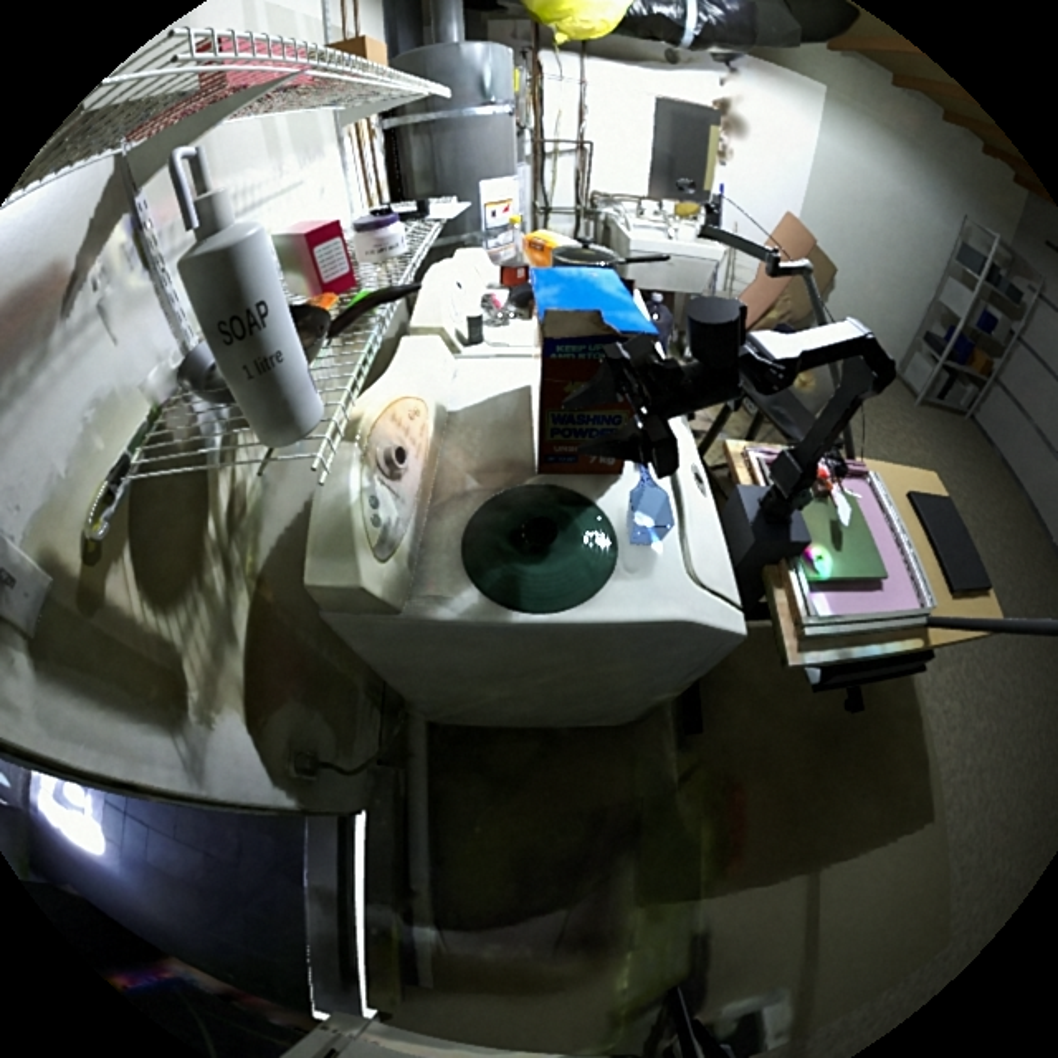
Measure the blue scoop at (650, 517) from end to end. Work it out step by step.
Physical span: about 11.2 cm
Edge pixels: (650, 474), (650, 545)
Span in the image = 545 - 474 = 71 px
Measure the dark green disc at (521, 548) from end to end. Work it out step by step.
Physical span: about 24.2 cm
Edge pixels: (461, 548), (617, 548)
Span in the image = 617 - 461 = 156 px
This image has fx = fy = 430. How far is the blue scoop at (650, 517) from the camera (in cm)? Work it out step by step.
Depth = focal length * physical span / span in the image = 430 * 11.2 / 71 = 67.8 cm
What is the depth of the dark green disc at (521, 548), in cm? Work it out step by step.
Depth = focal length * physical span / span in the image = 430 * 24.2 / 156 = 66.7 cm
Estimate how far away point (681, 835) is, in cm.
107.0
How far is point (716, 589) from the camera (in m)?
0.666
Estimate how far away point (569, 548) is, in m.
0.647
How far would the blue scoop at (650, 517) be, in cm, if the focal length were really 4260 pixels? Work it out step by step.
Depth = focal length * physical span / span in the image = 4260 * 11.2 / 71 = 672.0 cm
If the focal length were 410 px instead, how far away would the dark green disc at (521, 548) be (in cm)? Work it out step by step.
Depth = focal length * physical span / span in the image = 410 * 24.2 / 156 = 63.6 cm
